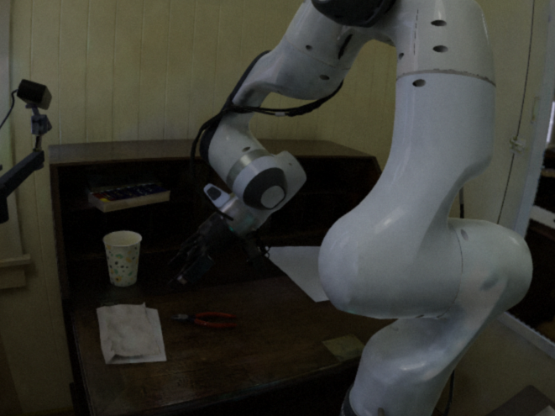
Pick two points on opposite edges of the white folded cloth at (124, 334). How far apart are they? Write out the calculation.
Real span ~ 12.1 cm
Endpoints: (100, 337), (161, 330)
Apparent span = sqrt((161 - 100)**2 + (337 - 330)**2) = 61 px
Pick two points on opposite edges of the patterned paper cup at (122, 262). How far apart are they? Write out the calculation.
Real span ~ 13.0 cm
Endpoints: (122, 231), (122, 286)
Apparent span = 286 - 231 = 55 px
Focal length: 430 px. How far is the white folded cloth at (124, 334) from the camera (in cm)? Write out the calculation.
Distance from the camera = focal length * real span / apparent span = 430 * 12.1 / 61 = 85.3 cm
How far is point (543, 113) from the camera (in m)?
1.09
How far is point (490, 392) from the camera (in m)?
1.43
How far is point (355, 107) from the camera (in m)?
1.59
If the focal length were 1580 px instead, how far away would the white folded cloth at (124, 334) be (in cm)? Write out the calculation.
Distance from the camera = focal length * real span / apparent span = 1580 * 12.1 / 61 = 313.4 cm
